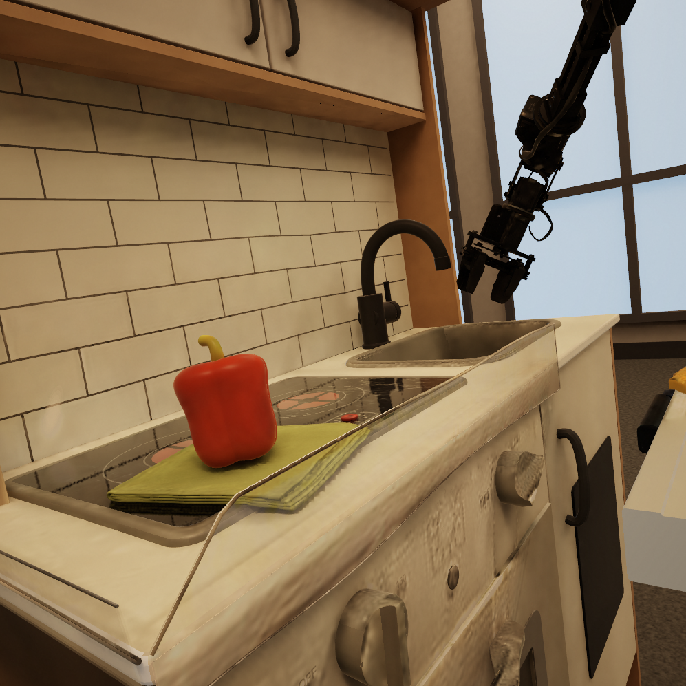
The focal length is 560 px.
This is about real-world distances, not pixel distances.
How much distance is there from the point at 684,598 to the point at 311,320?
1.070m

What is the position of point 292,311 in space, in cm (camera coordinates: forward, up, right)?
(62.2, 3.5, -5.7)

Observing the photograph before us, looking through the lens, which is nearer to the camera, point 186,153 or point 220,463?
point 220,463

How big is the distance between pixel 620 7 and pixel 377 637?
463mm

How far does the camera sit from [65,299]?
1.389ft

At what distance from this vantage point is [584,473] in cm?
48.3

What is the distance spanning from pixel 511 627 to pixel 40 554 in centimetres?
29.1

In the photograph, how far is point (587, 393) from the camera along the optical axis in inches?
22.79

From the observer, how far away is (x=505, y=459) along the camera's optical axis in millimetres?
384

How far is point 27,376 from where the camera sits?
40.0 cm

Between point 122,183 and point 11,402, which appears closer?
point 11,402

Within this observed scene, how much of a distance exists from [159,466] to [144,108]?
1.081 ft

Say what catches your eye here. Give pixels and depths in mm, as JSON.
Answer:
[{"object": "stove knob", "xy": [367, 658], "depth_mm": 234}, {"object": "red pepper", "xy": [224, 425], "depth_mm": 278}]

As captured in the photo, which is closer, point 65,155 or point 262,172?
point 65,155

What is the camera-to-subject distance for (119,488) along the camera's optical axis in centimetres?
28.3

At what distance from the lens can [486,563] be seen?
1.198 feet

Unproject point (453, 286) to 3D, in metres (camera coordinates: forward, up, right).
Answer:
(0.778, 0.079, 0.154)

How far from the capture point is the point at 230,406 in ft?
0.912
